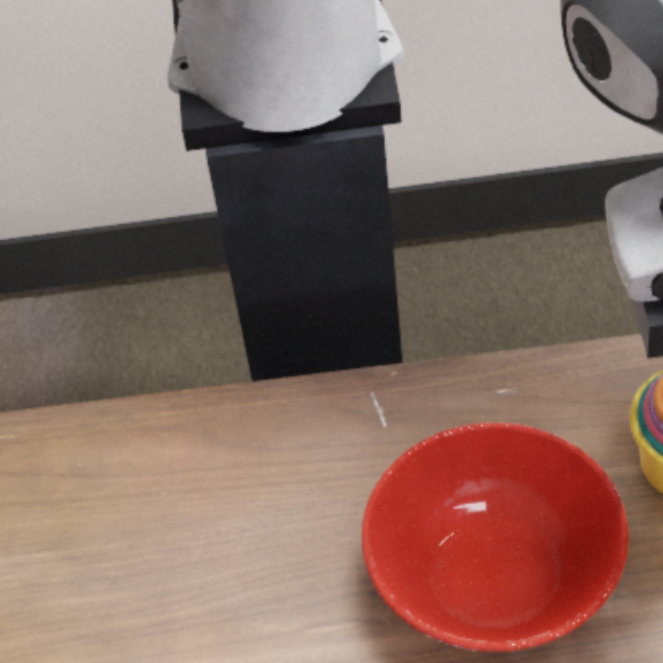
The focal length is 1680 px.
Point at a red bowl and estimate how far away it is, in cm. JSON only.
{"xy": [509, 575], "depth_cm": 106.9}
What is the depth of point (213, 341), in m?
2.344
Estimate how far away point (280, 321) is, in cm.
148.1
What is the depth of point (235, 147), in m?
1.313
